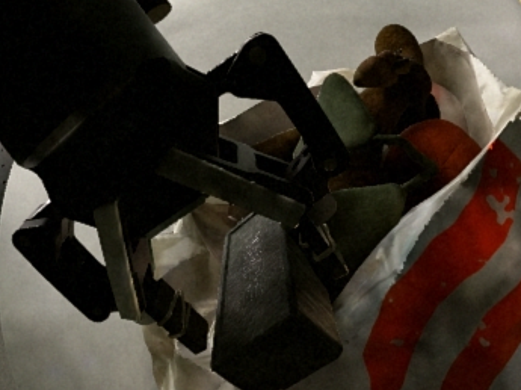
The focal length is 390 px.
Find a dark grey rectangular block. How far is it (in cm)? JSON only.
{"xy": [274, 300], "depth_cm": 16.2}
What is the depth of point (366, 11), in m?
0.418
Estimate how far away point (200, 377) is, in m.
0.203
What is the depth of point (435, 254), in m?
0.167
